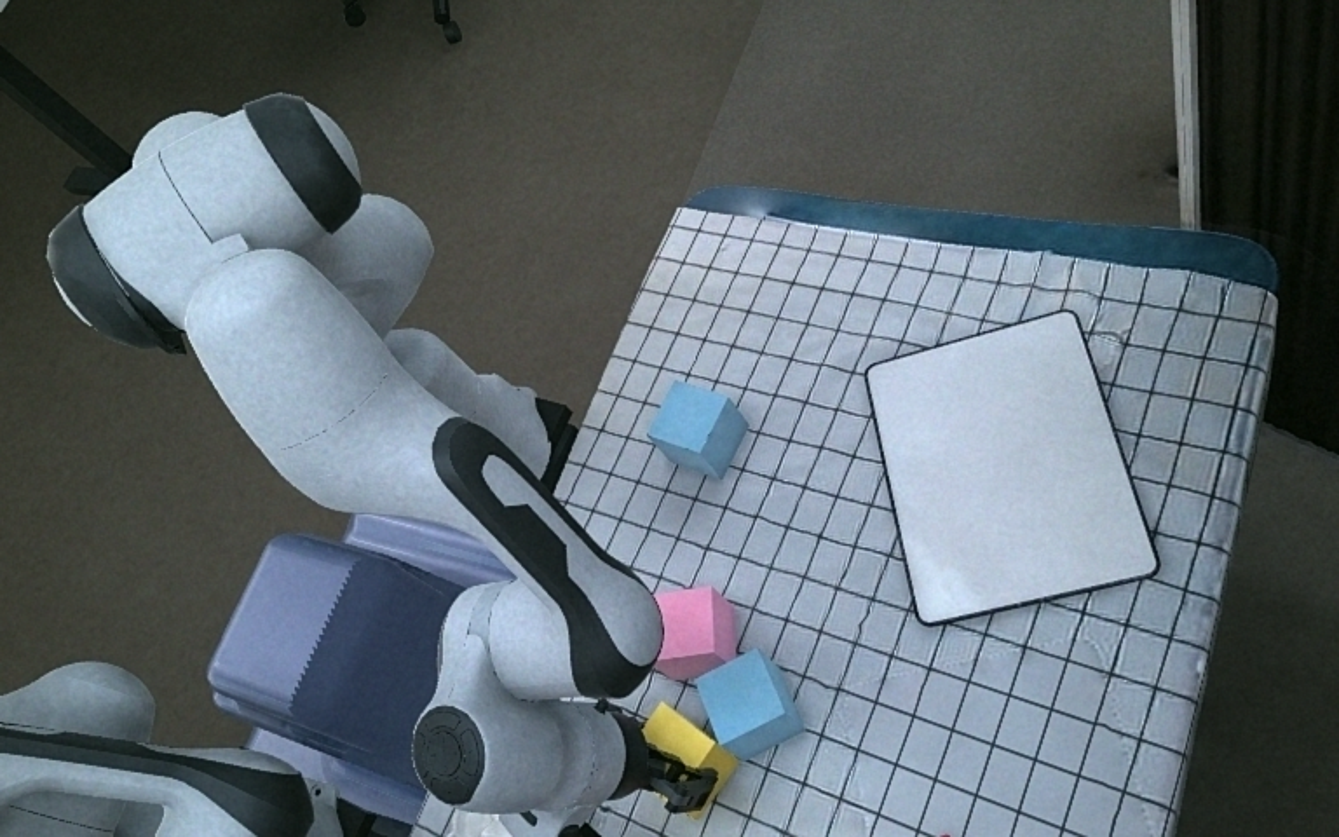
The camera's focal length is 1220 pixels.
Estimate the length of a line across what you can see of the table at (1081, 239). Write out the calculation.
Real span ≈ 63.4 cm
Edge pixels: (723, 186), (1279, 269)
Span in the image = √((1279 − 723)² + (269 − 186)²) = 562 px
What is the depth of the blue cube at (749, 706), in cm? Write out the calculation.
Real span ≈ 9.4 cm
Edge pixels: (727, 662), (770, 747)
Span in the image = √((770 − 727)² + (747 − 662)²) = 95 px
Depth = focal length × real span ÷ span in the image = 1220 × 9.4 ÷ 95 = 120.7 cm
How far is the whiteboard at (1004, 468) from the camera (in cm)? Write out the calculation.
Real span ≈ 22.8 cm
Edge pixels: (889, 498), (1118, 440)
Span in the image = √((1118 − 889)² + (498 − 440)²) = 236 px
Depth = focal length × real span ÷ span in the image = 1220 × 22.8 ÷ 236 = 117.9 cm
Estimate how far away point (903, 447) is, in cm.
126.0
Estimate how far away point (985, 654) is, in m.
1.138
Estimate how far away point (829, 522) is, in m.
1.259
